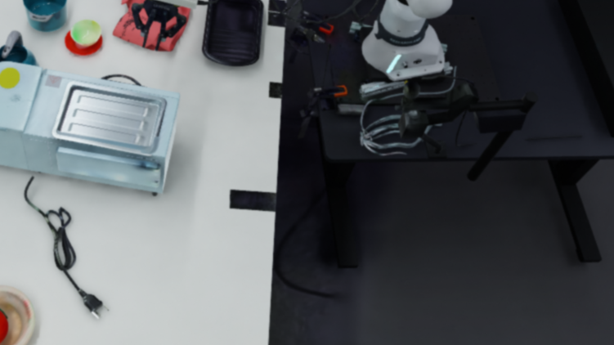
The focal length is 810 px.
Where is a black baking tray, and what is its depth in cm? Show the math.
Location: (244, 33)
Opposite edges: (205, 25), (261, 30)
Apparent size = √((261 − 205)² + (30 − 25)²) = 56 px
Real size ≈ 15.4 cm
Depth = focal length × real size ÷ apparent size = 810 × 15.4 ÷ 56 = 222.8 cm
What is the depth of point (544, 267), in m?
2.781
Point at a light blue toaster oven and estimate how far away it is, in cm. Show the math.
Location: (6, 113)
Opposite edges: (58, 175), (79, 74)
Apparent size = √((79 − 58)² + (175 − 74)²) = 103 px
Real size ≈ 24.4 cm
Depth = focal length × real size ÷ apparent size = 810 × 24.4 ÷ 103 = 191.9 cm
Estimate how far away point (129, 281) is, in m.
1.811
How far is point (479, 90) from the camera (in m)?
2.220
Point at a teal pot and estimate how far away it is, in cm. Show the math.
Location: (45, 15)
Opposite edges: (24, 6), (67, 3)
Apparent size = √((67 − 24)² + (6 − 3)²) = 43 px
Real size ≈ 11.2 cm
Depth = focal length × real size ÷ apparent size = 810 × 11.2 ÷ 43 = 211.0 cm
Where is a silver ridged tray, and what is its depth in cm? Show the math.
Location: (126, 108)
Opposite edges: (58, 108), (161, 127)
Apparent size = √((161 − 58)² + (127 − 108)²) = 105 px
Real size ≈ 23.2 cm
Depth = focal length × real size ÷ apparent size = 810 × 23.2 ÷ 105 = 179.0 cm
